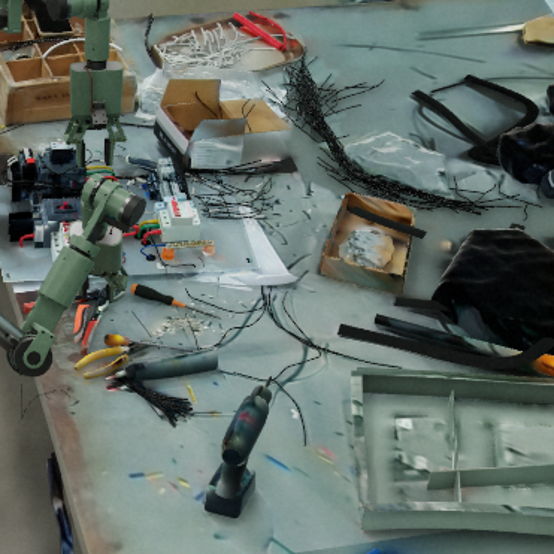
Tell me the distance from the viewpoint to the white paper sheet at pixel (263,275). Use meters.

4.48 metres

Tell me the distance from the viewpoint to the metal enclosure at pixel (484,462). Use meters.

4.10 metres

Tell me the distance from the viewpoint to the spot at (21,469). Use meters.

4.92 metres

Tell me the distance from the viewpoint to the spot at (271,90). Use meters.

4.95 metres

